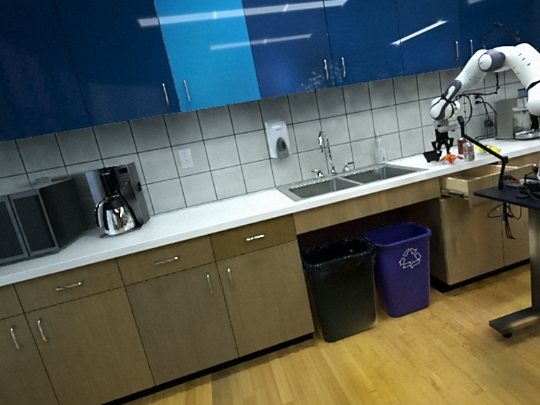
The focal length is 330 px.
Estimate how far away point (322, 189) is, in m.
2.289
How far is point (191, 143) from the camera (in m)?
2.148
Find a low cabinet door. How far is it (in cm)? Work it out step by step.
Pixel: (194, 304)
Endpoints: (140, 335), (226, 309)
Span in pixels = √((226 - 140)² + (335 - 309)²) = 90 px
True span ≈ 43.2 cm
Depth = focal length × true span / span in pixels = 330 × 43.2 / 90 = 158.4 cm
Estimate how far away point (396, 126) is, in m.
2.520
